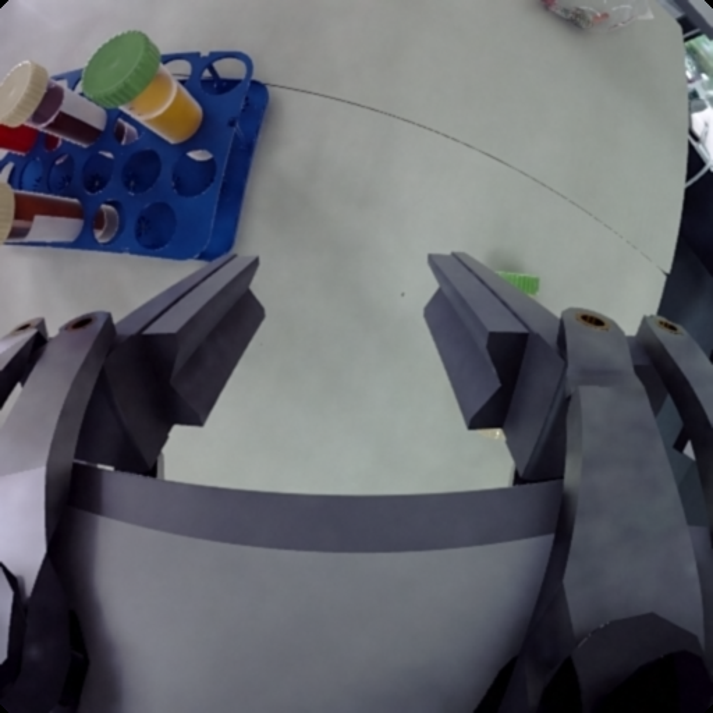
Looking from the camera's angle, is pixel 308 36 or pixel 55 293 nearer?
pixel 308 36

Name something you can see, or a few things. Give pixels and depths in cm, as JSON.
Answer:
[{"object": "dark red test tube", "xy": [67, 217], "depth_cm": 13.8}]

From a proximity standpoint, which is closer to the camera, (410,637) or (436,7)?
(410,637)

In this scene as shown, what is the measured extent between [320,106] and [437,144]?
84 millimetres

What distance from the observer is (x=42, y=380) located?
0.029m

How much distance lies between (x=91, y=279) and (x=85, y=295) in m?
0.015

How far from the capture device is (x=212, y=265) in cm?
8.9

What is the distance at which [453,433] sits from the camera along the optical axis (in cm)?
25.9

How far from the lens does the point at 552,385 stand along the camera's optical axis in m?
0.045

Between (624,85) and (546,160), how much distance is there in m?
0.161

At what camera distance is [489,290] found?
7.0cm

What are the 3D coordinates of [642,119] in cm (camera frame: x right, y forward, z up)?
(27.9, 19.3, 23.2)

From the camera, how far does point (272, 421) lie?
245mm

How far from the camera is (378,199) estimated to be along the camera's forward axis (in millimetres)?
209

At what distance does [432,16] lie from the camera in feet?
0.551

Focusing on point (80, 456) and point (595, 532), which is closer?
point (595, 532)

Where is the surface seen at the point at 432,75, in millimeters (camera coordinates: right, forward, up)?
(55, 185, 202)

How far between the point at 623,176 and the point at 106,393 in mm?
362
